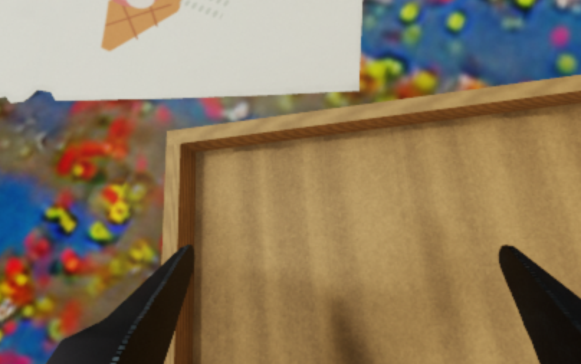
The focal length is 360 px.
* **the spot at pixel (443, 52) vs the spot at pixel (91, 209) farther:** spot at pixel (91, 209)
* **the spot at pixel (544, 53) z-depth (inches):** 7
* **camera range to the spot at pixel (368, 240) (inches):** 7
* **camera-nearest of the spot at pixel (298, 311) and the spot at pixel (79, 259):** spot at pixel (298, 311)
